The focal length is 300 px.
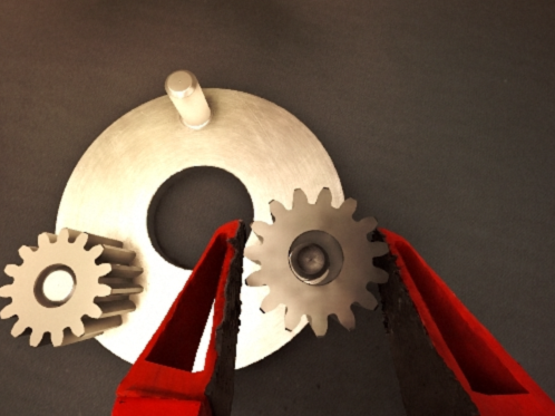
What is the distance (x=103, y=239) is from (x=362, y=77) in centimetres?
15.2

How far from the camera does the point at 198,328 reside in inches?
3.07

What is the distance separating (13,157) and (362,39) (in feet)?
0.664

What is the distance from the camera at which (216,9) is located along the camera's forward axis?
0.590ft

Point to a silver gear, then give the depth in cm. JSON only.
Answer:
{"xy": [322, 228], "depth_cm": 8.7}

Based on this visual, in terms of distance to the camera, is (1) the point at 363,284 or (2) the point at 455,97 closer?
(1) the point at 363,284

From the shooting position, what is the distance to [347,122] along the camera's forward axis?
160 mm

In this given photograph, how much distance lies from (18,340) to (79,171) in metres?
0.083

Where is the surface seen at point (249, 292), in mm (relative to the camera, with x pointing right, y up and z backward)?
(-13, -37, -132)

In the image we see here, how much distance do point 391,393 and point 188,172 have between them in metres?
0.138

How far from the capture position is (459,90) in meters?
0.163

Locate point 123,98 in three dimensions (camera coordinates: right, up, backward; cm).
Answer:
(-8.6, 6.1, -16.6)

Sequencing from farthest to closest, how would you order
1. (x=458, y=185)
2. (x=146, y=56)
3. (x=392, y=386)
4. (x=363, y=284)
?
(x=146, y=56), (x=458, y=185), (x=392, y=386), (x=363, y=284)

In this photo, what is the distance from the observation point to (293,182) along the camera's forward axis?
14.4 centimetres

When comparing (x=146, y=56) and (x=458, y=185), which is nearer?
(x=458, y=185)

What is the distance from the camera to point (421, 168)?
0.500 ft

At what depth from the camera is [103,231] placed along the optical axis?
14.0 cm

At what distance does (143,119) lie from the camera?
0.154 m
